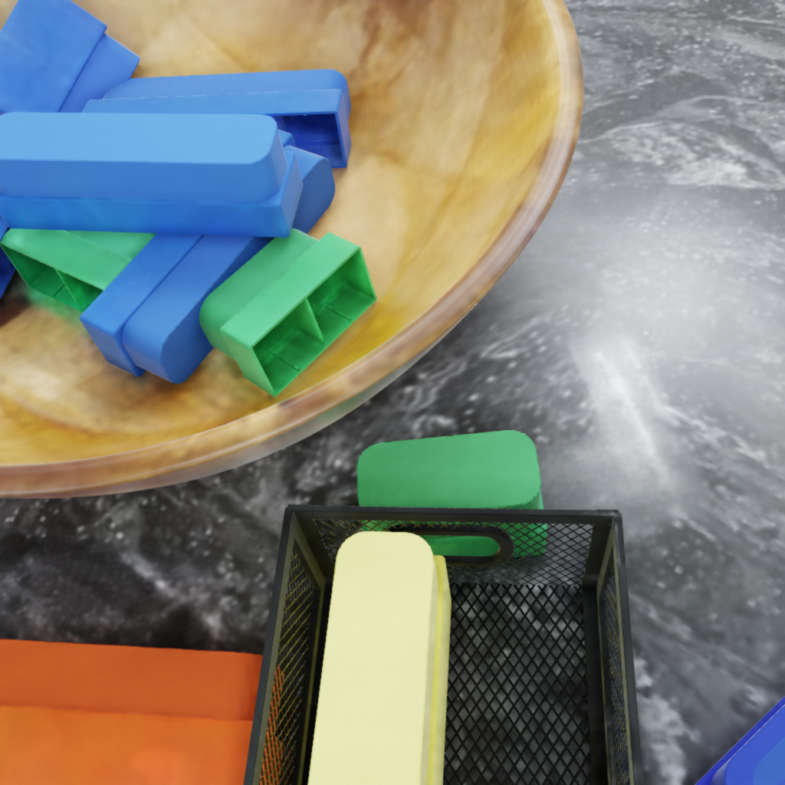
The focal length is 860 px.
A grasp on the green block at column 300, row 296 requires a jaw opening of about 6.6 cm.
The distance between the camera and the green block at column 300, row 296 comes out to 33.5 cm.
